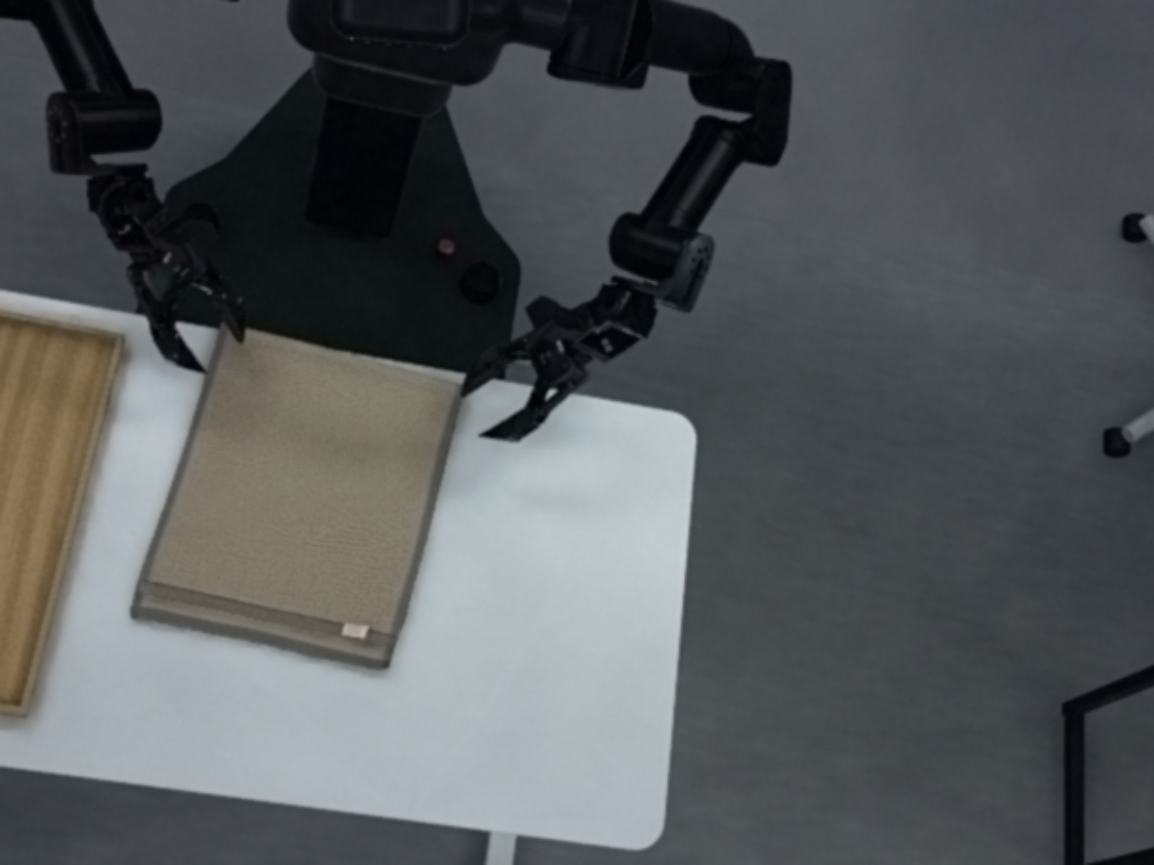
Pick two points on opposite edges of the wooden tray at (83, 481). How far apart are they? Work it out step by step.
Physical size: about 49.7 cm
Opposite edges: (22, 717), (122, 335)
Size in pixels = sqrt((122 - 22)^2 + (717 - 335)^2) = 395 px
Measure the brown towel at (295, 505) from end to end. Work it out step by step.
Physical size: about 40.3 cm
Opposite edges: (260, 644), (335, 350)
Size in pixels = sqrt((335 - 260)^2 + (644 - 350)^2) = 303 px
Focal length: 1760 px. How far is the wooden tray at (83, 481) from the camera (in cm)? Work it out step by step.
Distance from the camera = focal length * physical size / size in pixels = 1760 * 49.7 / 395 = 221.4 cm
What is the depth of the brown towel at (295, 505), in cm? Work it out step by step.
Distance from the camera = focal length * physical size / size in pixels = 1760 * 40.3 / 303 = 234.1 cm
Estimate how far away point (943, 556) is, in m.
3.380
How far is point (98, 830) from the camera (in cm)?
281.5
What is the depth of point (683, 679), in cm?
315.6
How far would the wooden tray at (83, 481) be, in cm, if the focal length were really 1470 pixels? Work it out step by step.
Distance from the camera = focal length * physical size / size in pixels = 1470 * 49.7 / 395 = 185.0 cm
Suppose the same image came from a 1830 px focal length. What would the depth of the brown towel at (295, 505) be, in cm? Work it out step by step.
Distance from the camera = focal length * physical size / size in pixels = 1830 * 40.3 / 303 = 243.4 cm
